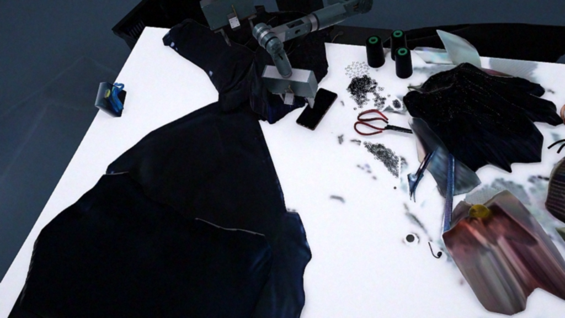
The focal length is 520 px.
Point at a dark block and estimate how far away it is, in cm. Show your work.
Location: (116, 97)
Endpoints: (97, 95), (124, 102)
Apparent span = sqrt((124 - 97)^2 + (102 - 95)^2) = 28 px
True span: about 10.4 cm
Distance = focal length * true span / apparent span = 520 * 10.4 / 28 = 193.1 cm
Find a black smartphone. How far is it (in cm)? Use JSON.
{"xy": [319, 107], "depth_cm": 175.4}
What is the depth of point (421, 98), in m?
1.618
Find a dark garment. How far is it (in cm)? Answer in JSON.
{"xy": [234, 191], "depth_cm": 166.5}
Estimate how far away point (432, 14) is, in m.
2.856
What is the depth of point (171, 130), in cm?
184.5
